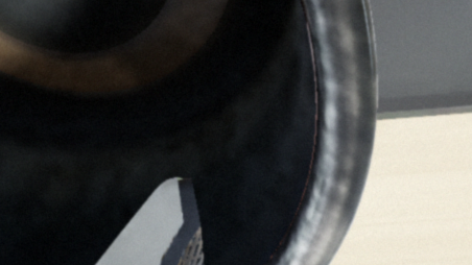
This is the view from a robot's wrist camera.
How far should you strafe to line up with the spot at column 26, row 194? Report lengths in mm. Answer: left: 133
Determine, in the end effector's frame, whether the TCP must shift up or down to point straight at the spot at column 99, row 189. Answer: down
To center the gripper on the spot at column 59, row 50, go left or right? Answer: left
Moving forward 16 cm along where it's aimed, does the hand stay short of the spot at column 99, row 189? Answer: No.
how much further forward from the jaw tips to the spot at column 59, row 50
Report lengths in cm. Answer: 14.4
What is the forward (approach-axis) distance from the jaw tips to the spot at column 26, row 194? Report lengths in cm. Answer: 10.4
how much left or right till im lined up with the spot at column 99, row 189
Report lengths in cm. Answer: left: 9.9
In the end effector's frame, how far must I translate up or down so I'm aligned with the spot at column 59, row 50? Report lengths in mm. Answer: down: 36
